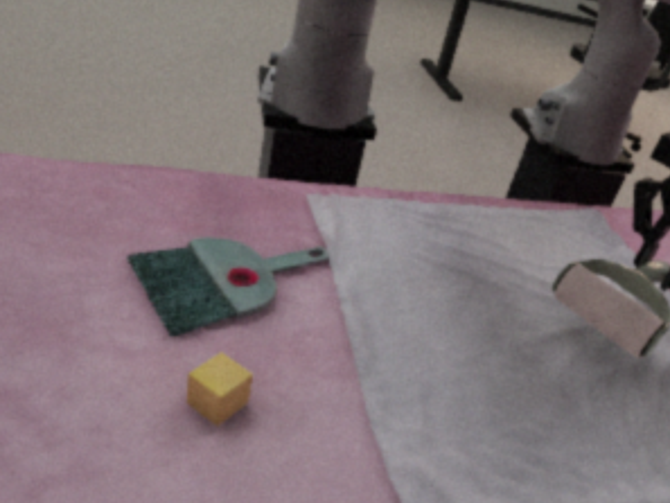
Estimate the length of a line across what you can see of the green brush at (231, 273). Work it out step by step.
Physical span ~ 18.3 cm
Edges: (149, 296), (324, 248)
Span in the image = sqrt((324 - 149)**2 + (296 - 248)**2) = 181 px
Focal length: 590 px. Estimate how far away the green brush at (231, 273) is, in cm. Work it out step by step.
Distance from the camera = focal length * physical span / span in the image = 590 * 18.3 / 181 = 59.7 cm
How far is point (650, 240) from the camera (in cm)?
65.9
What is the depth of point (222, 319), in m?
0.521
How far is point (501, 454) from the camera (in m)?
0.477
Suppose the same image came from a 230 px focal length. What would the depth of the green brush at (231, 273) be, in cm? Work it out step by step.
Distance from the camera = focal length * physical span / span in the image = 230 * 18.3 / 181 = 23.3 cm
